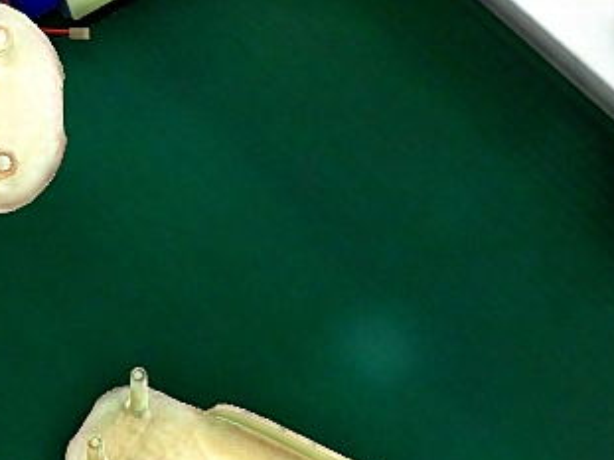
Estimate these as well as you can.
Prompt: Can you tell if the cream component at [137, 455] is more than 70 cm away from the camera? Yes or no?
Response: No.

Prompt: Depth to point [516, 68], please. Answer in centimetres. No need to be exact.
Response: Close to 37 cm.

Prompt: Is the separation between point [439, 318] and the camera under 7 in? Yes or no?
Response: No.

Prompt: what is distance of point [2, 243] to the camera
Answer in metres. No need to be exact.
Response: The camera is 0.33 m from point [2, 243].

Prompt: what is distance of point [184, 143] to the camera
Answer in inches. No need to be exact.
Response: Roughly 14 in.

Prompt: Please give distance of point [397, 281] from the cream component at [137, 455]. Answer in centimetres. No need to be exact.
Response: About 8 cm apart.

